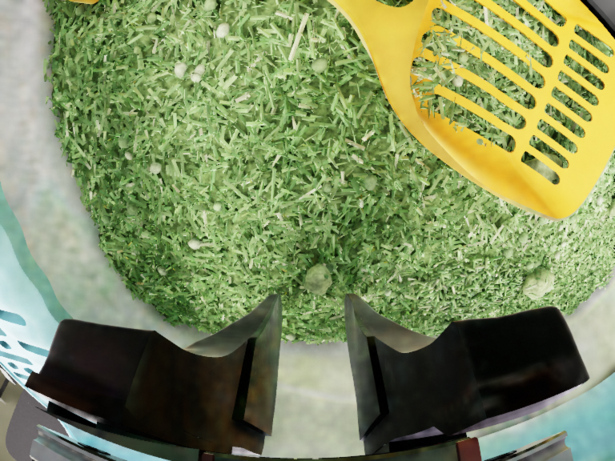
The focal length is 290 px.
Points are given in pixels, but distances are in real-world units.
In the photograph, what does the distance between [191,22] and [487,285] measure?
199 mm

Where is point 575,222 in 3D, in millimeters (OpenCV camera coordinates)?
(166, -5, 124)

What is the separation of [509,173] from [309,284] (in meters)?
0.107

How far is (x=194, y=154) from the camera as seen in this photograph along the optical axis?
4.47 inches

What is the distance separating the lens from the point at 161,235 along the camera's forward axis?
0.445 feet

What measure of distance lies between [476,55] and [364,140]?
58 mm

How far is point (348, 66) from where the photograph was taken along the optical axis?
93mm

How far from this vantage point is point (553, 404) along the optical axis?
13.3 cm

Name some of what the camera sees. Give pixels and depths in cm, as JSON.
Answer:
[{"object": "yellow-orange litter scoop", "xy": [392, 30], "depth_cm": 6.1}]

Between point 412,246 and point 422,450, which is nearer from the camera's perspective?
point 422,450

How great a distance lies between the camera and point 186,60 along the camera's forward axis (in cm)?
9.0

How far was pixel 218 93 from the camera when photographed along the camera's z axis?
9.6 centimetres

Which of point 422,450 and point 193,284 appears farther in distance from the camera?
point 193,284

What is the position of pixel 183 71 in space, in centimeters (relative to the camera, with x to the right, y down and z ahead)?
(-4.7, -6.0, 9.1)

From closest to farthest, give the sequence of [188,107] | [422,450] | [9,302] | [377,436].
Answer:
[422,450]
[9,302]
[377,436]
[188,107]

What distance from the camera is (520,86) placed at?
8.5 centimetres

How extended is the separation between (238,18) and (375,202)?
9.3 cm

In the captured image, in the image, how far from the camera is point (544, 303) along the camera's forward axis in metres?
0.170
